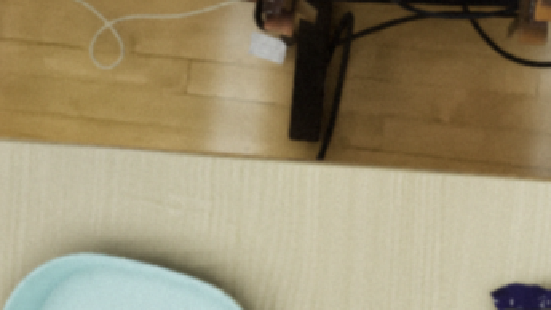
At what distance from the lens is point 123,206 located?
22.90 inches

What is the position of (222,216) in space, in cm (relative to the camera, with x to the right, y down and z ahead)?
(-3.6, 4.3, 56.9)

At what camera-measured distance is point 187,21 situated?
129.5 centimetres

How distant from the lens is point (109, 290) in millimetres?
583

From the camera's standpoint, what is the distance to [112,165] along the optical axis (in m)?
0.581

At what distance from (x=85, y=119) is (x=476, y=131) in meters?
0.637

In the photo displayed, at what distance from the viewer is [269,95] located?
4.182 ft

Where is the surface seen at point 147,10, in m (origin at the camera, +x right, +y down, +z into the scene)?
(-0.204, -0.236, 1.306)

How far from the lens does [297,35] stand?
4.046 feet

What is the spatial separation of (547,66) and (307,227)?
768 millimetres

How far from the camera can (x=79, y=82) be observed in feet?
4.374

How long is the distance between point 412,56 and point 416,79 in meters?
0.036

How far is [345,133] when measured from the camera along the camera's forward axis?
1.254 m

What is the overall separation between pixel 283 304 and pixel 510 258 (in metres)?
0.164

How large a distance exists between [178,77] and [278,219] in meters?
0.776

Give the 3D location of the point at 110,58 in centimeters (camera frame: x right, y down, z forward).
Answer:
(-26.3, -15.9, 132.1)

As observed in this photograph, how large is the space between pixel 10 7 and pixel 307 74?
0.506 metres

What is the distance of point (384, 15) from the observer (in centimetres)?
123.3
